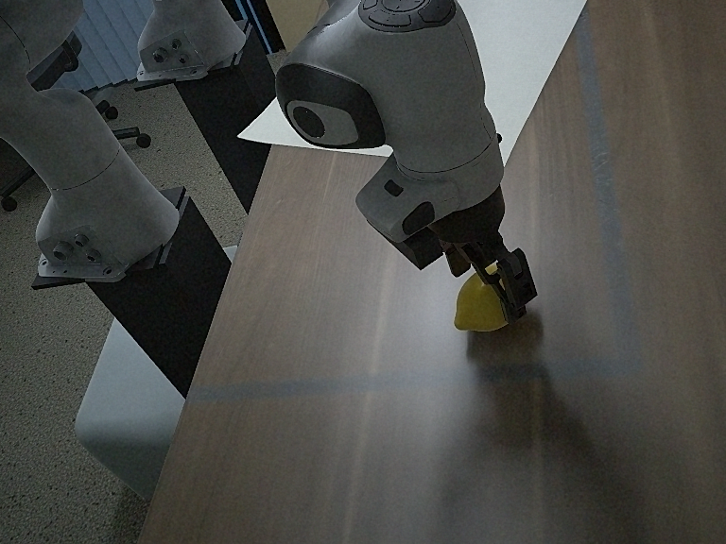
The estimated depth of the spot at pixel column 597, row 162 from the camera is 0.90 m.
Looking through the camera, the spot at pixel column 419, row 415 is about 0.74 m away.
Relative to the camera, the spot at pixel column 505, row 508 sits at a depth of 0.65 m.
The scene depth at the spot at pixel column 679, row 226 is 0.80 m.
Taking depth into account, the spot at pixel column 505, row 508 and the spot at pixel column 419, row 415 are 0.13 m apart.
The photo places the spot at pixel column 666, row 505 at a depth of 0.61 m.
The photo places the spot at pixel column 419, row 535 at a depth of 0.65 m.
